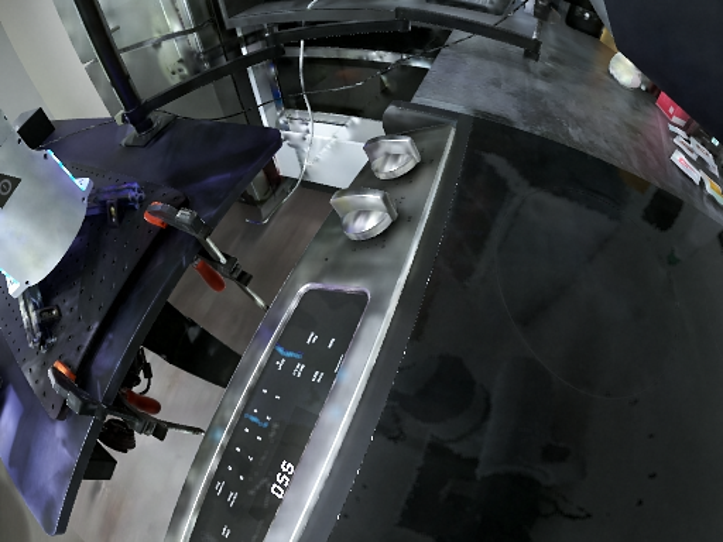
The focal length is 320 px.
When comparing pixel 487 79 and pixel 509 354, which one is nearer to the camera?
pixel 509 354

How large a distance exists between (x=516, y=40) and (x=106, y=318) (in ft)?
2.149

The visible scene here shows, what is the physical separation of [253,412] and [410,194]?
0.227m

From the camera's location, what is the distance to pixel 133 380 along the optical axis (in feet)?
1.144

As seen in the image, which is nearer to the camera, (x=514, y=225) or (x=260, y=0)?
(x=514, y=225)

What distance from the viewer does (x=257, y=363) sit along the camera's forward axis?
24.3 cm

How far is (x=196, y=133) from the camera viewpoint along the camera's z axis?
0.412 m

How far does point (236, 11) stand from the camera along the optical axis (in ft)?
2.507

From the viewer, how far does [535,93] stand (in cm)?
37.8

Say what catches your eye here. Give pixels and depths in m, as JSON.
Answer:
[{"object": "stove knob", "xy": [373, 216], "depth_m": 0.254}]

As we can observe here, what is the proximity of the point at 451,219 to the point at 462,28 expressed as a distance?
1.259 feet

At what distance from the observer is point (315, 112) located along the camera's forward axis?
1.142 metres

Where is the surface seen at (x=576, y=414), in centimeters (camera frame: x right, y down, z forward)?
(14.6, 9.7, 16.7)

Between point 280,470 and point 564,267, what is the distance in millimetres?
263

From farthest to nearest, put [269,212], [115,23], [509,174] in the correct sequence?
[269,212], [115,23], [509,174]

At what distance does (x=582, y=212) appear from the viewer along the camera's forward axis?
9.92 inches

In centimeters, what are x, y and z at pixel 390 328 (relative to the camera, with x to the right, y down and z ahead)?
(1.9, 3.8, 20.9)

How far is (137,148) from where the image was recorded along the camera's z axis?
0.415m
